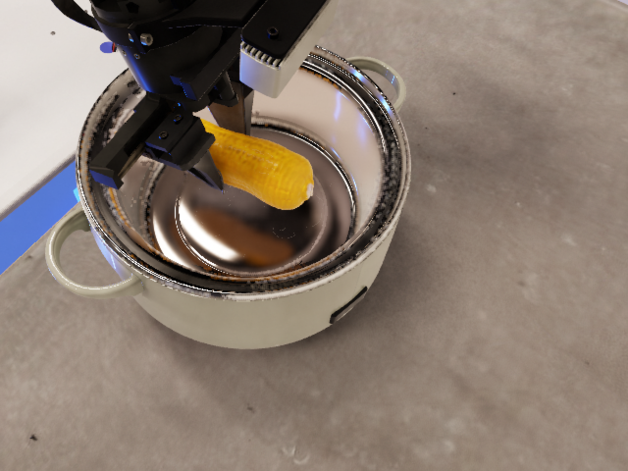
How far is point column 337, row 225 from the corn cob seen at column 230, row 150? (Unit: cm) 13.1 centimeters.
Measure how far point column 146, row 466 and point column 444, row 383 are from each other. (Unit: cm) 25.0 centimeters.
I'm trying to figure out if the corn cob seen at column 230, row 150 or point column 404, row 326 is closer to the camera. Which? The corn cob seen at column 230, row 150.
Find the depth of point column 337, row 225. (Unit: cm) 40.6 centimeters.
Is point column 146, row 466 at less than 10 centimeters from the camera? No.
How distant is point column 296, row 313 from point column 229, row 161? (Unit: cm) 11.4 centimeters.
